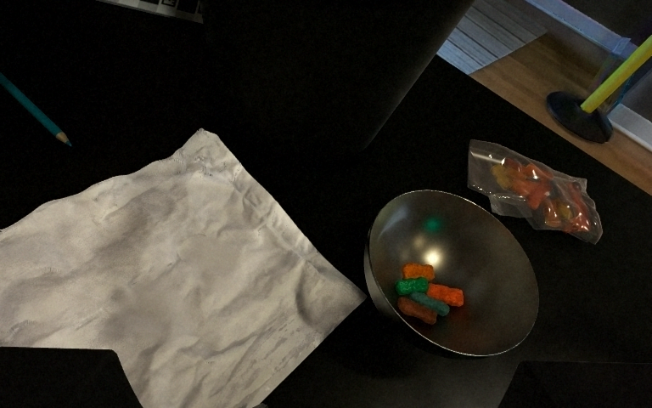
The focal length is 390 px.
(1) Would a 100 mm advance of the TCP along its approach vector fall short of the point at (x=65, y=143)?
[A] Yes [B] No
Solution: [A] Yes
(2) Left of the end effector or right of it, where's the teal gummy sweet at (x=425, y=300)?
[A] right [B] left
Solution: [A] right
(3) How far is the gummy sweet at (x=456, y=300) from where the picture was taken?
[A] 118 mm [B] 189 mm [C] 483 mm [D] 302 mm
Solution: [D] 302 mm
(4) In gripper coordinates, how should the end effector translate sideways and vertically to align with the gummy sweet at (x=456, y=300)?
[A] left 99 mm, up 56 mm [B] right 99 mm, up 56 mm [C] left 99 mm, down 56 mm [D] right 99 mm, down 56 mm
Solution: [D] right 99 mm, down 56 mm
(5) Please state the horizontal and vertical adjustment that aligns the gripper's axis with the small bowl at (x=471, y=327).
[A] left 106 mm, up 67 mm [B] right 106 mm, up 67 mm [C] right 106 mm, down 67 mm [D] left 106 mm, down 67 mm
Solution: [C] right 106 mm, down 67 mm
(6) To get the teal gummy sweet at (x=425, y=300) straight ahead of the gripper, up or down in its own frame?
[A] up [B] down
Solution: [B] down
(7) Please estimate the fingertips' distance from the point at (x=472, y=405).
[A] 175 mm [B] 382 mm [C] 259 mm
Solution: [A] 175 mm
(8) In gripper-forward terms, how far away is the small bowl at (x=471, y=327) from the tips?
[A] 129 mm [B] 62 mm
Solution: [A] 129 mm
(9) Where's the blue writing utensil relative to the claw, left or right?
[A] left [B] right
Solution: [A] left
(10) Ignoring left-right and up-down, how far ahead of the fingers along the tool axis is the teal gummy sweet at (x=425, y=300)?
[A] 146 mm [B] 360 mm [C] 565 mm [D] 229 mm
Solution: [A] 146 mm
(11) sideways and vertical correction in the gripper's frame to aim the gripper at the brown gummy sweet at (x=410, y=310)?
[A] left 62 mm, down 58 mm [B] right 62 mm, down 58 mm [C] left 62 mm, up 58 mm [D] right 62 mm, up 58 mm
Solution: [B] right 62 mm, down 58 mm
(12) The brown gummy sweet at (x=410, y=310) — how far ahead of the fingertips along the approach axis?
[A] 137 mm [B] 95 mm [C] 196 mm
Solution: [A] 137 mm
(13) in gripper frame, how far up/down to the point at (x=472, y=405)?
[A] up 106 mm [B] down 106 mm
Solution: [B] down 106 mm
